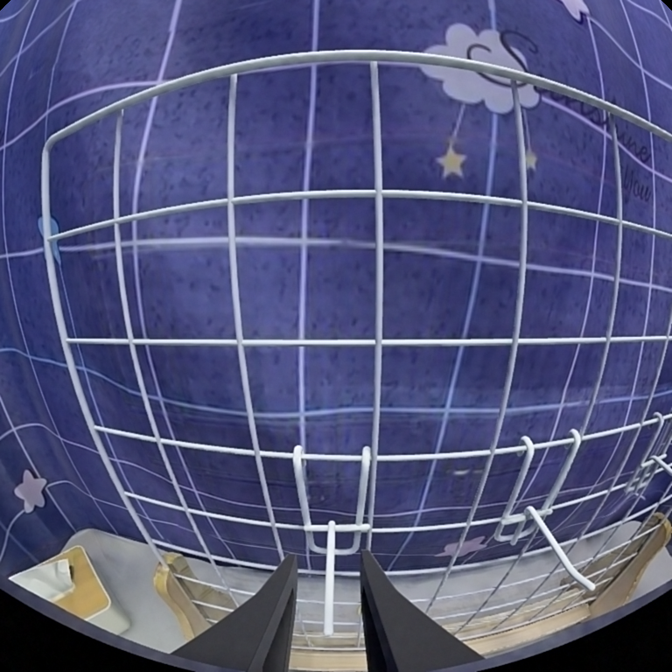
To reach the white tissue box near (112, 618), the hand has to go left.
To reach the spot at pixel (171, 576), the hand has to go left.
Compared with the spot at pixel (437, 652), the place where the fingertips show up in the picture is higher.
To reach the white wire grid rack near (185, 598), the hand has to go left.
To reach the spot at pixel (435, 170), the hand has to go right.
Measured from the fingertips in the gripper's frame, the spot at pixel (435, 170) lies 5.8 cm right, 17.3 cm up and 7.4 cm forward.
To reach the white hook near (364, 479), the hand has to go right.
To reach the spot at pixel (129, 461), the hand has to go left.
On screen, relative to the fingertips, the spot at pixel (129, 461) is higher.
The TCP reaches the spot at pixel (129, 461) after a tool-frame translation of 21.3 cm left, 6.5 cm down and 15.5 cm forward.
